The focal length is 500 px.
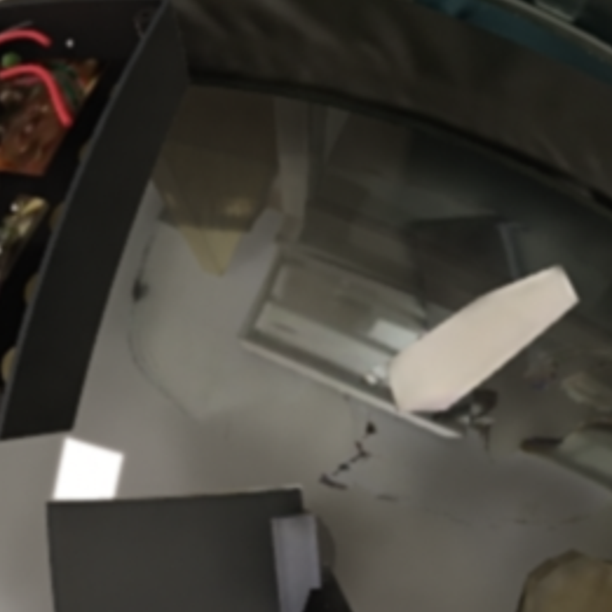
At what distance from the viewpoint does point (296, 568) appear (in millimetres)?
124

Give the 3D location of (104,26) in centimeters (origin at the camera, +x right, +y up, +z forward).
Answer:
(-7.3, 10.6, 15.9)

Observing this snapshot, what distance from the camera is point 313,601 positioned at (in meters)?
0.116

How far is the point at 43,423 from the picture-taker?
130 mm

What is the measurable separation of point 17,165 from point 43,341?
2.71 inches

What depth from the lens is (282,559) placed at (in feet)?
0.409

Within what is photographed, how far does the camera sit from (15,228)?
0.140 meters

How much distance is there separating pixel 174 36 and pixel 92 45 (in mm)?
39

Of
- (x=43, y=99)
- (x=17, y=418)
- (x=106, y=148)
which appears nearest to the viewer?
(x=17, y=418)

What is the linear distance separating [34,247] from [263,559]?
13.5 cm

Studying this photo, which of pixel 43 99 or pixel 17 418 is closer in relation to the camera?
pixel 17 418

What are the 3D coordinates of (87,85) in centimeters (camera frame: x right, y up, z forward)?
(-7.6, 8.1, 15.7)

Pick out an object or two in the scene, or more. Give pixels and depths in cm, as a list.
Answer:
- paint brush [580,606]: 13.0 cm

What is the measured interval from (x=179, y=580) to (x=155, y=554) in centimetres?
1.1

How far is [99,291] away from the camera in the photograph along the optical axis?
6.07 inches

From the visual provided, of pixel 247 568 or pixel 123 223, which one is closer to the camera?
pixel 247 568

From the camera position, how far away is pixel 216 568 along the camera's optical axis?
0.133 meters

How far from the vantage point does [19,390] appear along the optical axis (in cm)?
11.5
